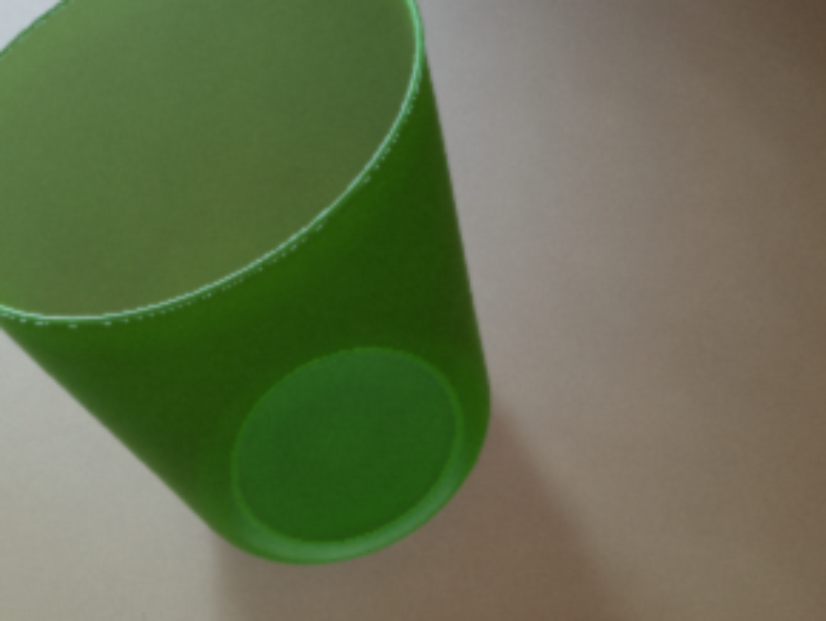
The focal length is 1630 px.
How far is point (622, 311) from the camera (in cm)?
29.1
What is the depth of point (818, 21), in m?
0.31
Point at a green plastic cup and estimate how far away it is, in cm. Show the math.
Position in the image: (175, 195)
Edges: (49, 8), (489, 426)
Span in the image = √((489 - 49)² + (426 - 8)²) = 607 px
Real span ≈ 9.9 cm
Distance from the camera = focal length · real span / span in the image = 1630 · 9.9 / 607 = 26.6 cm
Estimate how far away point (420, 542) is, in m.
0.28
